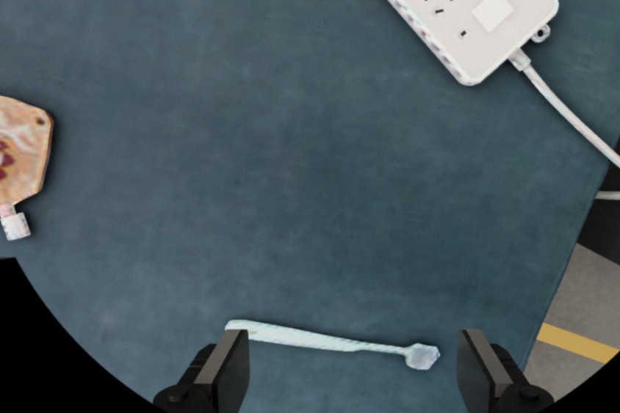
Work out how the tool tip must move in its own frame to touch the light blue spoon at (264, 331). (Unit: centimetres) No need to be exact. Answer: left: 8 centimetres / down: 11 centimetres / forward: 25 centimetres
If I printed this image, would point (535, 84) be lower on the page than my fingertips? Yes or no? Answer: no
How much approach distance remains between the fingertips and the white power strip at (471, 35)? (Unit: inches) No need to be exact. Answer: about 9 inches
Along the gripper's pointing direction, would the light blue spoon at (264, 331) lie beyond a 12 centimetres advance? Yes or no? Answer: yes
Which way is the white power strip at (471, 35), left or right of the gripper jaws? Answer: right
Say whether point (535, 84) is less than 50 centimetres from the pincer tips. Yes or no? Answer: yes
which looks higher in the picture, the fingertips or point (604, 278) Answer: point (604, 278)
